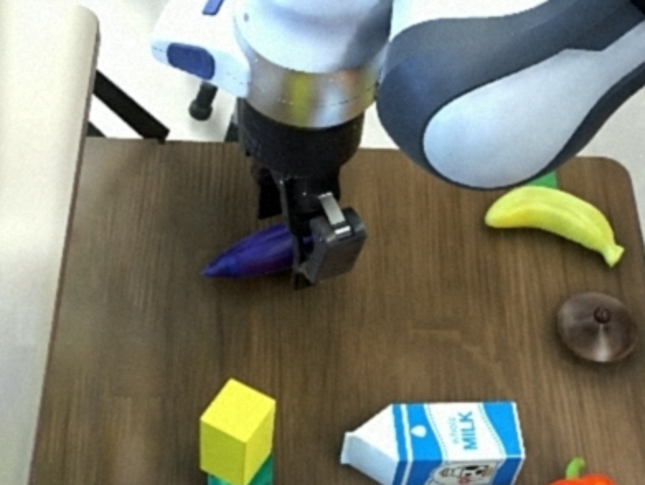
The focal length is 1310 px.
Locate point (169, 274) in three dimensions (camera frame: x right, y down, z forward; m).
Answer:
(-0.106, 0.022, 0.897)

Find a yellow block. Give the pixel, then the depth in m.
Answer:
(233, 413), 0.721 m

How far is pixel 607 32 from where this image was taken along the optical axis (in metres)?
0.556

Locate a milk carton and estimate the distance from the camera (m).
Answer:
(404, 436), 0.791 m

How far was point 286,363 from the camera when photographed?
0.861 meters

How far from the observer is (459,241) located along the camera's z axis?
93.5 centimetres

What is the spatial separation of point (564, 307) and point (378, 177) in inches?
6.71

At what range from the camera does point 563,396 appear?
0.864m

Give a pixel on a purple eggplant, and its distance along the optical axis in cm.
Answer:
[258,246], 88.4 cm

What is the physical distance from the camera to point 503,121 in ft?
1.919

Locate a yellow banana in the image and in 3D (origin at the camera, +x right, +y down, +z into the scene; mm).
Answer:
[545,207], at (156, -25, 925)

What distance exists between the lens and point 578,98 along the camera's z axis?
22.90 inches

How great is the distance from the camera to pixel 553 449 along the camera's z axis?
2.754 ft

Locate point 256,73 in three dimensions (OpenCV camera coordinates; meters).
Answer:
(-0.036, -0.091, 0.708)

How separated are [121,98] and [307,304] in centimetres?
20.3

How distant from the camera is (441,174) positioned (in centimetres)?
61.9

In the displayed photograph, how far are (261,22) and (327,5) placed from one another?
47mm

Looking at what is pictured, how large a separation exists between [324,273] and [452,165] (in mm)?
222
